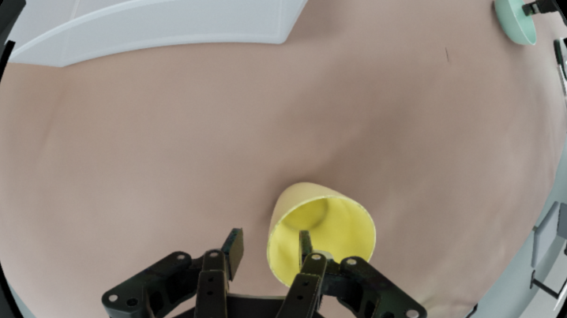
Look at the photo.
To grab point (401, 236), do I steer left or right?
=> Looks like right.
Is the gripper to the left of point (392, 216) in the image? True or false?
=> True.
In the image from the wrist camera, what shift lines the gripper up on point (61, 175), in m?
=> About 0.288 m left and 0.040 m up.
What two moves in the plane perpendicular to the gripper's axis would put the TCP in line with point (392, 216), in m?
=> The gripper should go 0.135 m right and 0.013 m down.
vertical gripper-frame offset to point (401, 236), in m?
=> Target offset 0.042 m down.
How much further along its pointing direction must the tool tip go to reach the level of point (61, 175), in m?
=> 0.032 m in the pointing direction.
